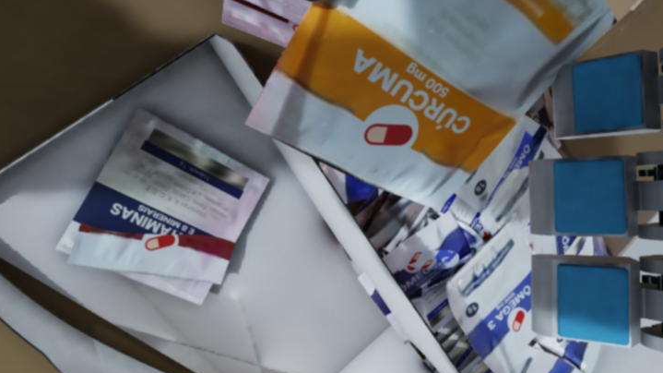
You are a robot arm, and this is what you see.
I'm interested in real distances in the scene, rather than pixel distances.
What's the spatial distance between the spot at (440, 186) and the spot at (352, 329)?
20.9 cm.
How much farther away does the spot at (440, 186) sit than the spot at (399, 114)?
2.7 cm.
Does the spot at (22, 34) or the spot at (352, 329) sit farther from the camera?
The spot at (352, 329).
